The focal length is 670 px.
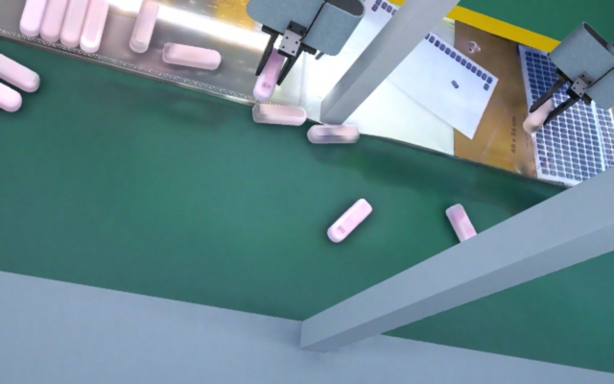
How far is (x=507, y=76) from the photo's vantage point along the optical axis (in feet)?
4.687

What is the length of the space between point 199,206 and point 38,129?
0.888 feet

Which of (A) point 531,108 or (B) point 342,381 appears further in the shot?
(A) point 531,108

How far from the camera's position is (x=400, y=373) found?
3.600 ft

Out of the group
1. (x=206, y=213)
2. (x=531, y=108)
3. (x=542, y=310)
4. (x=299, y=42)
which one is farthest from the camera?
(x=531, y=108)

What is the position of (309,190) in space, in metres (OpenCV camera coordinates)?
(0.004, -0.002, 1.168)

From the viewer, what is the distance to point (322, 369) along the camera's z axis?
1.051 metres

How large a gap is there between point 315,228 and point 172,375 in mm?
341

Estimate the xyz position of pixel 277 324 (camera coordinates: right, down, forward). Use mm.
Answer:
(-46, 206, 1049)

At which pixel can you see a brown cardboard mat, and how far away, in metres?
(505, 125), 1.375 metres

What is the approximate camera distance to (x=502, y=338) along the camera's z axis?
1.209m

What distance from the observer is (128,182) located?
105.2 centimetres

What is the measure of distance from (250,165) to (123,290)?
30.0 cm

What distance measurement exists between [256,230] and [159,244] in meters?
0.160

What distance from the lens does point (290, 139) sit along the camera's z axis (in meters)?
1.190

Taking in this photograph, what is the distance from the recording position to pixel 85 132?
1.056m

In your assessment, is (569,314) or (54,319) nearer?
(54,319)

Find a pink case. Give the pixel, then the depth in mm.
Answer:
[135, 43], 1099 mm

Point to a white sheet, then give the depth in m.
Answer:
(449, 104), 1.337 m

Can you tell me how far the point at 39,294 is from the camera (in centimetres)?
93.6
